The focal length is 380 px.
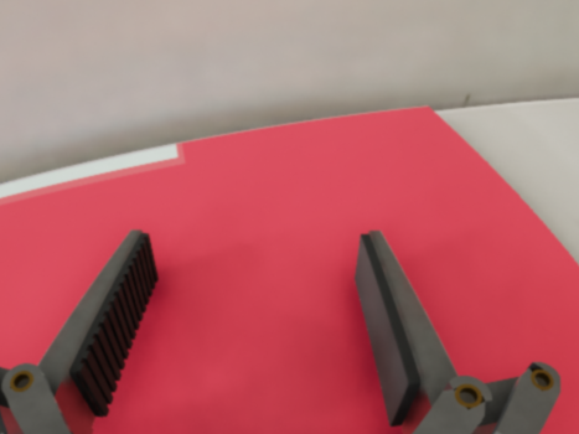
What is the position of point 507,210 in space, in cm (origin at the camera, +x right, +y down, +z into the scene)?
(10.9, -0.3, 16.8)

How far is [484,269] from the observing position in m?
0.14

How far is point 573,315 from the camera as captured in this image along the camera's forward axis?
0.408ft

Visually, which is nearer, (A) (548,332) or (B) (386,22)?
(A) (548,332)

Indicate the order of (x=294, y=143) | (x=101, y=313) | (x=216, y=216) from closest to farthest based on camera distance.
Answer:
(x=101, y=313) < (x=216, y=216) < (x=294, y=143)

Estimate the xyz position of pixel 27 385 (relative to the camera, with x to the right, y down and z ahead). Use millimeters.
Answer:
(-55, 36, 61)

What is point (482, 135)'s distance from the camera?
247 mm

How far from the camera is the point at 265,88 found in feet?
0.78

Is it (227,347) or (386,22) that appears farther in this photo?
(386,22)

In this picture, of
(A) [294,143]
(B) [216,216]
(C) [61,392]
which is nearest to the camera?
(C) [61,392]

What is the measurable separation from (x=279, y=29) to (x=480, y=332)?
0.639ft

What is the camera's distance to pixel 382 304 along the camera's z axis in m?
0.10

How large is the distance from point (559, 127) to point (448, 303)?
250mm

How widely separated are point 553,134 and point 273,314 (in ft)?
0.92

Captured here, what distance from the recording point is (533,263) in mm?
144

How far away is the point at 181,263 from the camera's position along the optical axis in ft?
0.47

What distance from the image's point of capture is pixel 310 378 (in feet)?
0.37

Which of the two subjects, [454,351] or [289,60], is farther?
[289,60]

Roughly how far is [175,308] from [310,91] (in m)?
0.18

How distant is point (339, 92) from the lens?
25.7 centimetres

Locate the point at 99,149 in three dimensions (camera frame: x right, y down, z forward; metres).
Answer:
(-0.125, -0.044, 0.224)

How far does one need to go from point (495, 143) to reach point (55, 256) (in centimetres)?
27.7

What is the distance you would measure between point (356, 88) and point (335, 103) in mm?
19
